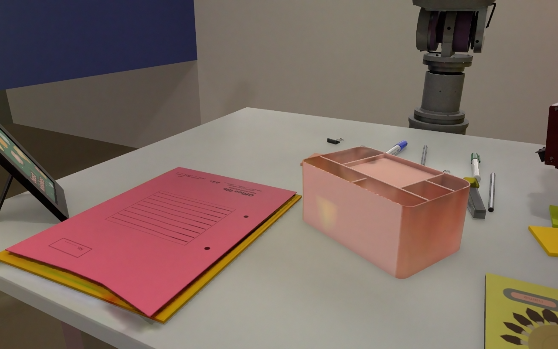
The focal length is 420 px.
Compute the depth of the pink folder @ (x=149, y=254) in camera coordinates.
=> 52.1 centimetres.
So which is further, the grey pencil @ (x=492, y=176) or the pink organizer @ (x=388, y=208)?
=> The grey pencil.
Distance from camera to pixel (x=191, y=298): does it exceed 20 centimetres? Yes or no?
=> Yes.
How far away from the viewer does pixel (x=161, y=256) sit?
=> 51.8 centimetres.
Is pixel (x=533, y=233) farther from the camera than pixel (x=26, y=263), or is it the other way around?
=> Pixel (x=533, y=233).
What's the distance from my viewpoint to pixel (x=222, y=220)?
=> 60.6 centimetres.
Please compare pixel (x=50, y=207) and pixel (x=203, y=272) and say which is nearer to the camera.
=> Pixel (x=203, y=272).
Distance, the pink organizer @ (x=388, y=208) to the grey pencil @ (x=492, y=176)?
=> 41.8 centimetres.
